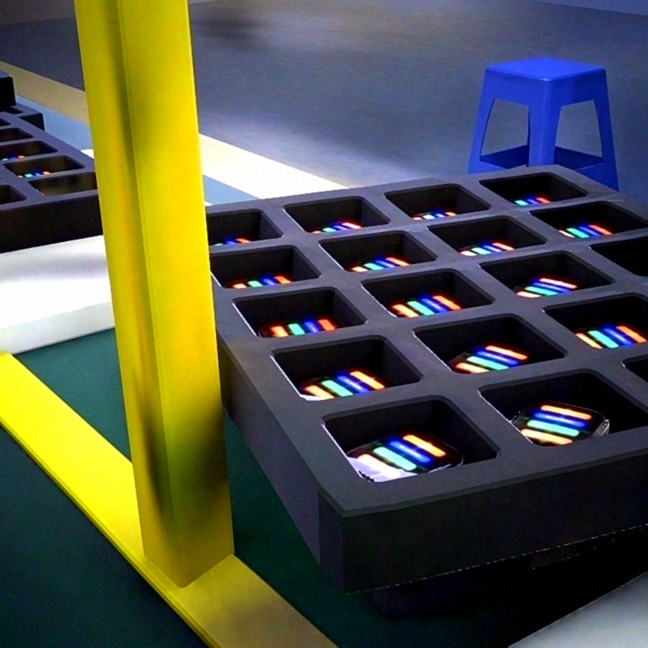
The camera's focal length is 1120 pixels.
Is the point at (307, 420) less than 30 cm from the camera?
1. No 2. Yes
1. No
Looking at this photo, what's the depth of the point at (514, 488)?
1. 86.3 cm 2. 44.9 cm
2. 44.9 cm
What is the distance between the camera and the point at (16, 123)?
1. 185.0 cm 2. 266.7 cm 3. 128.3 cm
3. 128.3 cm
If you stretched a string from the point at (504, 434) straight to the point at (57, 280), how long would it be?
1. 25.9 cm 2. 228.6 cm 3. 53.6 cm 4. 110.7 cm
3. 53.6 cm
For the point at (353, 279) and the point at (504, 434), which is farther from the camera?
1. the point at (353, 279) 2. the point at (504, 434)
1. the point at (353, 279)
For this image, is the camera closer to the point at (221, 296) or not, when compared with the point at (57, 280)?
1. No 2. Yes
2. Yes
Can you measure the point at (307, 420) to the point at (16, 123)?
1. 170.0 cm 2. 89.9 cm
2. 89.9 cm
